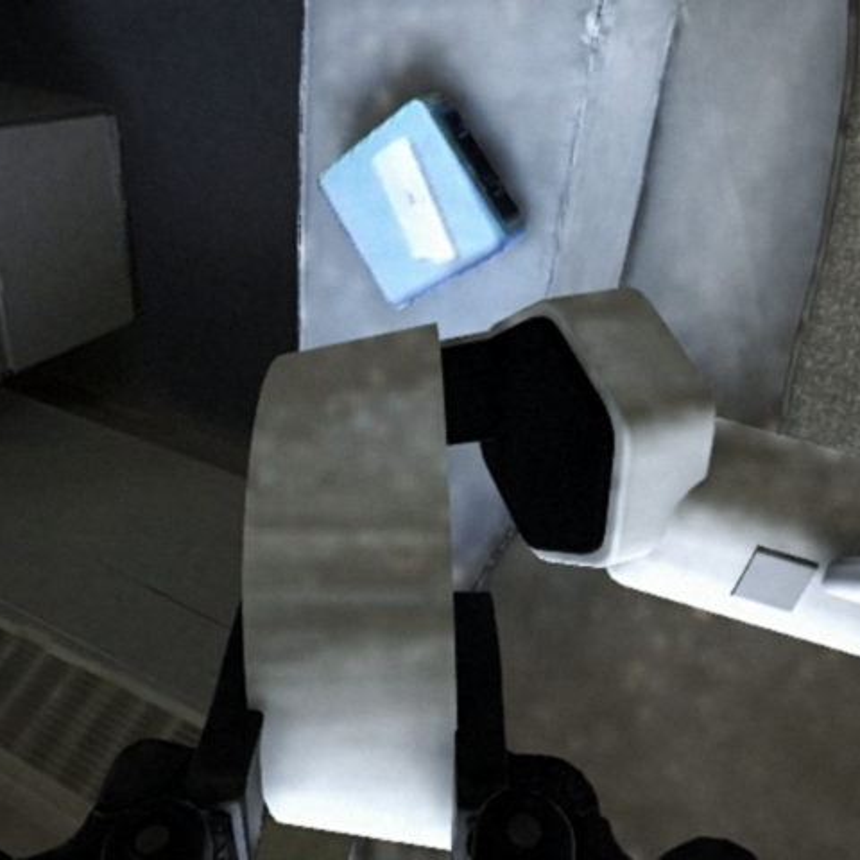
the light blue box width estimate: 12.2 centimetres
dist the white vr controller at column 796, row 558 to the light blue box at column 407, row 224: 49.5 centimetres
